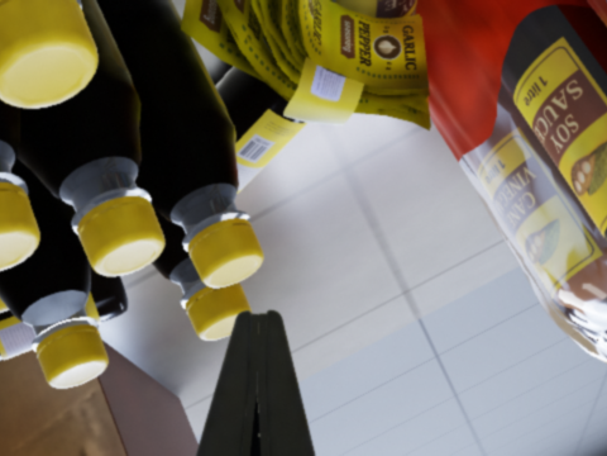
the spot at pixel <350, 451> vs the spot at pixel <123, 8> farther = spot at pixel <350, 451>
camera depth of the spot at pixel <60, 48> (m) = 0.24
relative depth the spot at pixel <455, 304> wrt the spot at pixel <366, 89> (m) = 0.83
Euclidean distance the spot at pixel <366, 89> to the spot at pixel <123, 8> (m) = 0.13
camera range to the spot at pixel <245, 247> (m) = 0.41
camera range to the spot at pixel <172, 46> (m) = 0.44
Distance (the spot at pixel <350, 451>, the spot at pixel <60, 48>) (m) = 1.77
